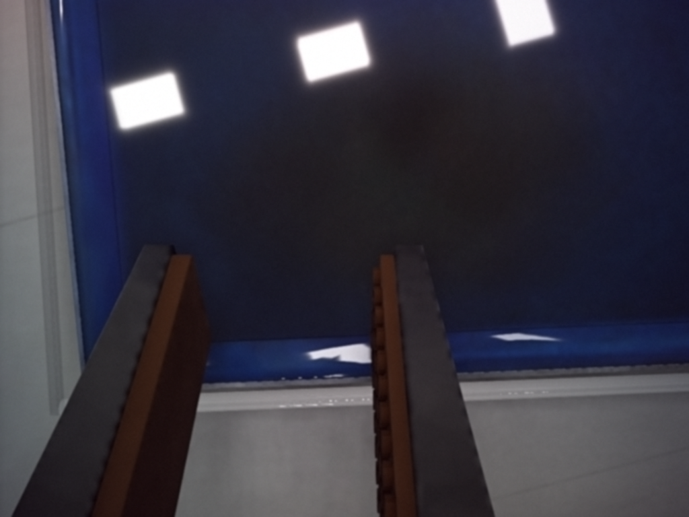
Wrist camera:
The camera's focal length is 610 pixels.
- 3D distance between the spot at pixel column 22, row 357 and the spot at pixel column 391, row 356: 3.9 in
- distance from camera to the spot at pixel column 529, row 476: 5.5 in
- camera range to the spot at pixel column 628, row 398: 5.4 in
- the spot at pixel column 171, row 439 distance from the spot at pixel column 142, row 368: 0.4 in
